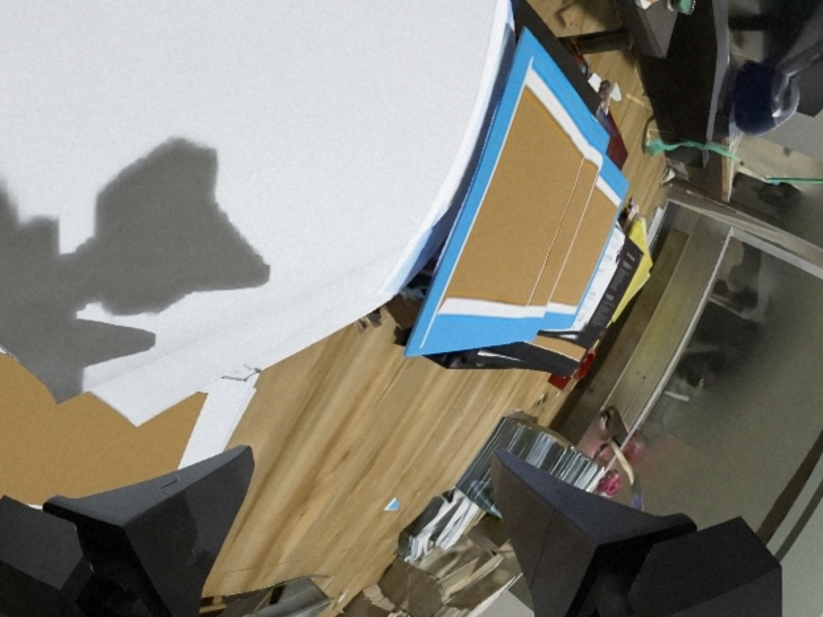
I need the offset from my fingertips to the blue edged brown cover at (536,247) along my own left/right, up/down and forward/back axes. (in m) Number only. Count right and up and forward as positive. Answer: (0.135, 0.025, 0.250)
is the surface at (315,102) more right than the gripper fingers
Return a boolean. Answer: false
Estimate the straight-line distance from the gripper tips to the surface at (424,123). (in m) Number only. Answer: 0.168
Is the fingertip distance to the surface at (119,227) shorter than 0.3 m? Return a boolean. Answer: true
How much does the wrist need to advance for the fingertips to be even with the surface at (315,102), in m? Number only. Answer: 0.059
